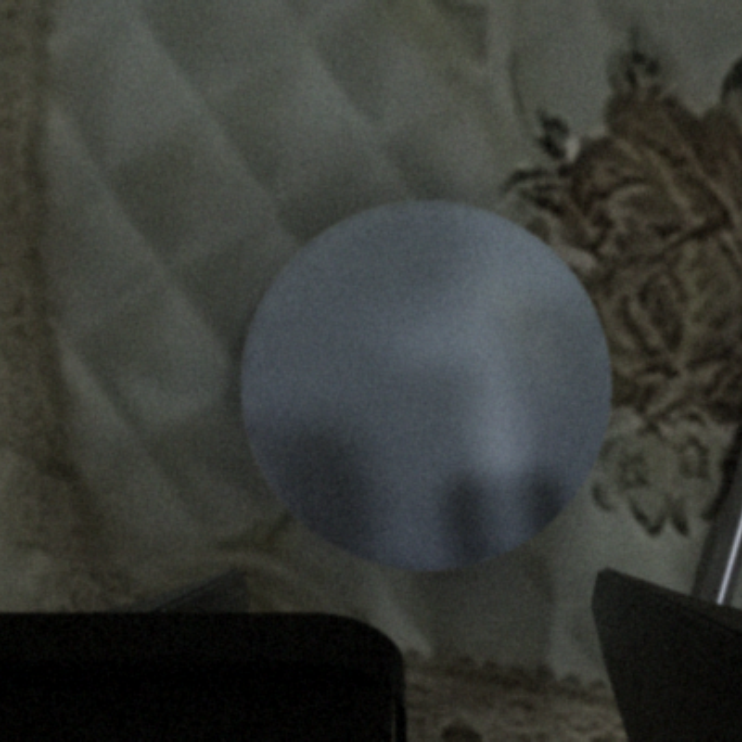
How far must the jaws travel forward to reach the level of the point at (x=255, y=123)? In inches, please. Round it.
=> 3 inches.
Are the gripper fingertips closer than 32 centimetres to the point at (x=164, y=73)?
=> yes
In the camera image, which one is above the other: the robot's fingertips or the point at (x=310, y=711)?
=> The robot's fingertips appear above the point at (x=310, y=711) in the camera image.
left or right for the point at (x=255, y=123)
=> It's left for the point at (x=255, y=123).
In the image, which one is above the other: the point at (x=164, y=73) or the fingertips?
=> The point at (x=164, y=73) appears above the fingertips in the image.
